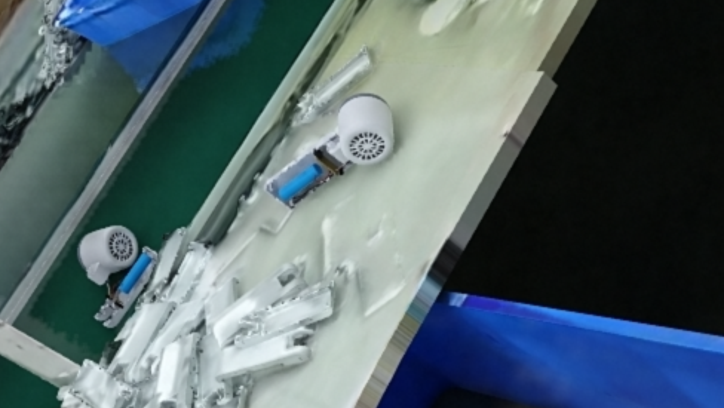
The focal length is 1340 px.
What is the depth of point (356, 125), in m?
1.319
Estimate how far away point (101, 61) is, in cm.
207.6
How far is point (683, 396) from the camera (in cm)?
113.2
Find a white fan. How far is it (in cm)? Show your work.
Pixel: (116, 254)
Edges: (84, 268), (131, 233)
Size in the image = √((131 − 84)² + (268 − 233)²) = 59 px
Actual size ≈ 7.0 cm
Distance = focal length × actual size ÷ size in the image = 1340 × 7.0 ÷ 59 = 159.0 cm
